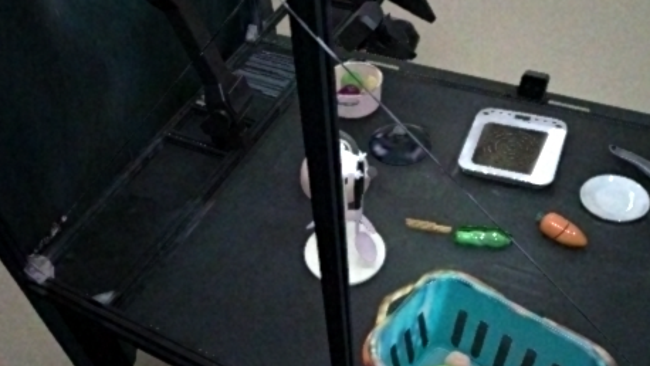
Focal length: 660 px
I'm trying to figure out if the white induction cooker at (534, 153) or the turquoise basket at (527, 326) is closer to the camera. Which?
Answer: turquoise basket
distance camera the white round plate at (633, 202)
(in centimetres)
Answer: 110.0
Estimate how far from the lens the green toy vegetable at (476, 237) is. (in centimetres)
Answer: 105.3
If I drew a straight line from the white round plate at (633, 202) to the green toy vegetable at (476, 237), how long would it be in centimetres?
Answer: 26.2
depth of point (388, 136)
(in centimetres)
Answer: 123.1
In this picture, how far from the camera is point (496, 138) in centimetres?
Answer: 118.4
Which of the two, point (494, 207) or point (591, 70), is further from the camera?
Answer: point (591, 70)
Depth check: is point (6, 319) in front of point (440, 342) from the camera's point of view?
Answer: no
